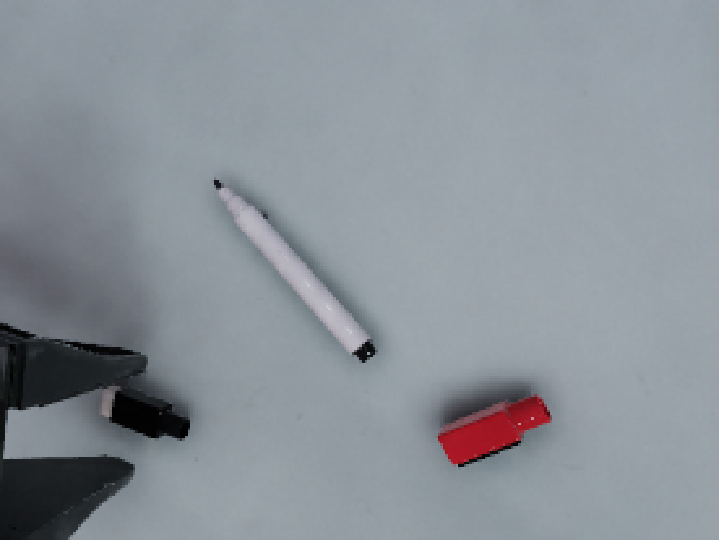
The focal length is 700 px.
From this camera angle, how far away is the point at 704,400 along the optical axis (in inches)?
9.33

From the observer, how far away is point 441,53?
24.6 cm

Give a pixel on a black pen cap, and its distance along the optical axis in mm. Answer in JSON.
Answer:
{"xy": [134, 410], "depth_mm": 276}

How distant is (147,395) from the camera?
28.4cm

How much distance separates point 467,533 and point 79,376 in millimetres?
145

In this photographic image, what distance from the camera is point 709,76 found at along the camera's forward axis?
229 mm

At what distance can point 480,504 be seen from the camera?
0.26m

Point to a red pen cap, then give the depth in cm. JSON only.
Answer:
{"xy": [488, 426], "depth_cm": 23.9}

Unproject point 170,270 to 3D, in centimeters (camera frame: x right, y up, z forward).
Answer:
(-8.0, 0.0, 28.0)

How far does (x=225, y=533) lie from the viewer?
284mm

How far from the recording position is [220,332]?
0.907 feet

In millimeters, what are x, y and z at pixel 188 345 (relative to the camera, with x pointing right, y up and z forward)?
(-73, -31, 281)

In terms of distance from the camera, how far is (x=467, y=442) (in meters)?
0.24

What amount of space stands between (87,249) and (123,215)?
0.082ft
